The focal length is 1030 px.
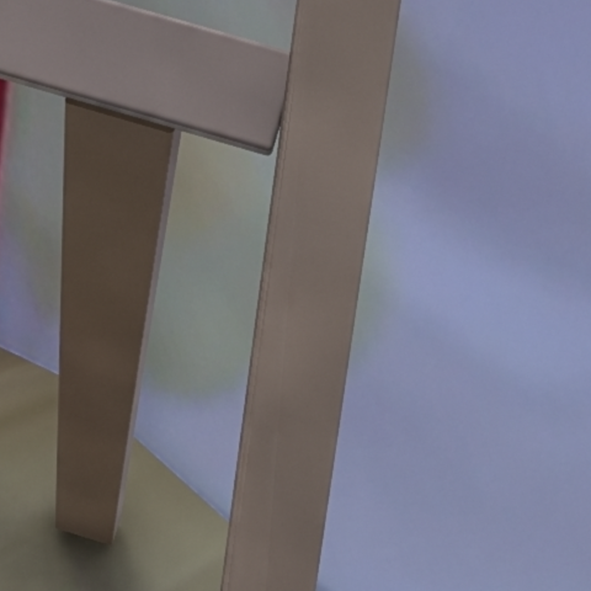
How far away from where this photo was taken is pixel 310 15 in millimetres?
191

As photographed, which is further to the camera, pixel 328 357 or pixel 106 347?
pixel 106 347

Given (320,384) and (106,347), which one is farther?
(106,347)

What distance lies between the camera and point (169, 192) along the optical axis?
222 millimetres

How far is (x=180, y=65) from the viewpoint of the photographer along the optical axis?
0.192 m

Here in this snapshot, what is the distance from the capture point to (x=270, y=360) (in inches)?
7.58

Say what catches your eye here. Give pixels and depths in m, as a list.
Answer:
- light wooden easel stand (51, 46): 0.191 m

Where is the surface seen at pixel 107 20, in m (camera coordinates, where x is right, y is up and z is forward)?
(-0.034, 0.050, 0.191)

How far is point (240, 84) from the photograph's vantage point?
0.192 metres

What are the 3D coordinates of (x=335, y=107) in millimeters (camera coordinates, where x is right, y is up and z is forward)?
(7, 33, 192)

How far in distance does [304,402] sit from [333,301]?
0.064ft

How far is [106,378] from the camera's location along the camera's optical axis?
27.2 cm

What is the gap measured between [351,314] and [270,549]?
0.156ft

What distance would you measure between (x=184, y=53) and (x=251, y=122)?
0.018 m

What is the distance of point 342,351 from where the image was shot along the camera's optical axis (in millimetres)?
193

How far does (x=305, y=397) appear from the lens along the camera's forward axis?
0.193m
